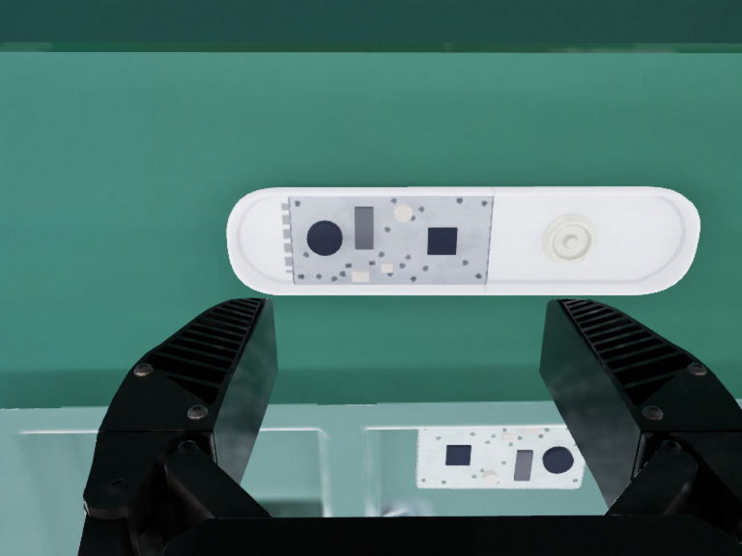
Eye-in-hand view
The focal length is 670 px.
Relative to my fingertips, how far to the side is the small white button at (572, 247)?
Right by 5.5 centimeters
For the TCP to reach the white remote case at (656, 229), what translation is needed in the TCP frame?
Right by 8.3 centimeters, up by 1.4 centimeters, forward by 2.8 centimeters
move needed by the fingertips to reach the surface at (299, 464), gripper frame
Left by 3.9 centimeters, down by 8.5 centimeters, forward by 2.8 centimeters
What's the range from the camera to the small white button at (572, 247)?
21.8 centimeters
